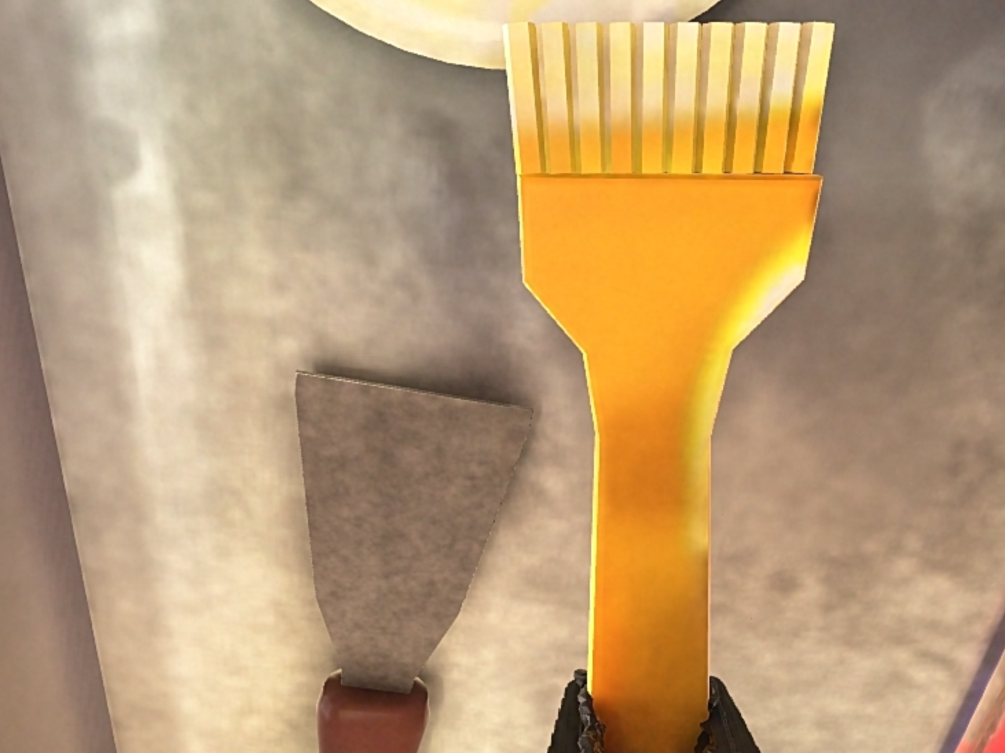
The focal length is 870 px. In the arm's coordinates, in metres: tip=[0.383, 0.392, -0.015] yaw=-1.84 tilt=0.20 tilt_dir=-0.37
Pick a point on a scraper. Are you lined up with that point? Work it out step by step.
Scraper: pixel (370, 533)
Going straight down, the gripper lands at: (620, 506)
Offset right in the picture ≈ -0.043 m
Offset up in the picture ≈ -0.001 m
Picture right, in the arm's axes = (cos(yaw), sin(yaw)) = (cos(-1.84), sin(-1.84)) = (-0.266, -0.964)
Picture up, in the arm's axes = (-sin(yaw), cos(yaw)) = (0.964, -0.266)
Move = offset right × picture right + offset up × picture up = -0.043 × (-0.266, -0.964) + (-0.001) × (0.964, -0.266) = (0.010, 0.042) m
New position = tip + move = (0.383, 0.392) + (0.010, 0.042) = (0.393, 0.434) m
Length of the move = √(0.010² + 0.042²) = 0.043 m
Lined up (within 0.02 m)? 0.043 ≥ 0.02, so no
